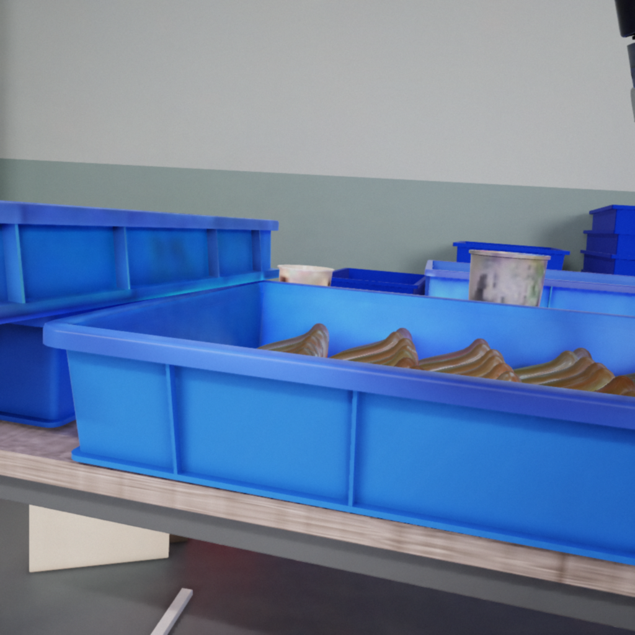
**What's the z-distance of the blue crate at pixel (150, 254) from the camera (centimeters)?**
Approx. 55 cm

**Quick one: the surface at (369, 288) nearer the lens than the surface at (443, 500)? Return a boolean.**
False

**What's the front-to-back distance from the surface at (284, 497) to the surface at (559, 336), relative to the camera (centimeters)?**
Approx. 30 cm

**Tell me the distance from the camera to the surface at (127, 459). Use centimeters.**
Approx. 42 cm

